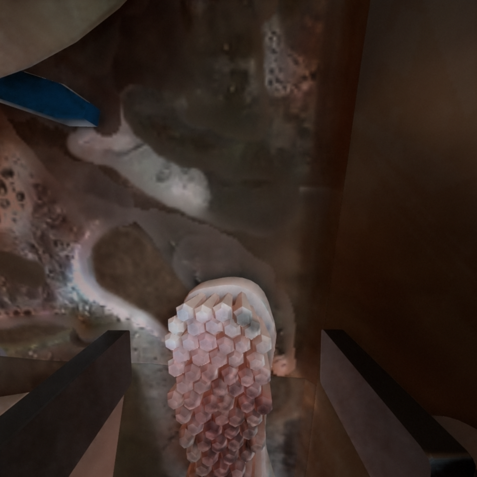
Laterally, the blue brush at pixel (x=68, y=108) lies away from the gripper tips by 7 cm to the left.
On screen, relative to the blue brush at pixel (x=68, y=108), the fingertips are lower.
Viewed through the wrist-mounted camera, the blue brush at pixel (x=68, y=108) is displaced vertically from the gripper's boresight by 11 cm up.
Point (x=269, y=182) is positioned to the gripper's right.
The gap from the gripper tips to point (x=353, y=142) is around 11 cm.
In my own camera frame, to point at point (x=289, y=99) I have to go up.
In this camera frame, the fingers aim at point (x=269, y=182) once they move up.
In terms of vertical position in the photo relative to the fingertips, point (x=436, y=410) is further down.
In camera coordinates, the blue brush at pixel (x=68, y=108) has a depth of 8 cm.
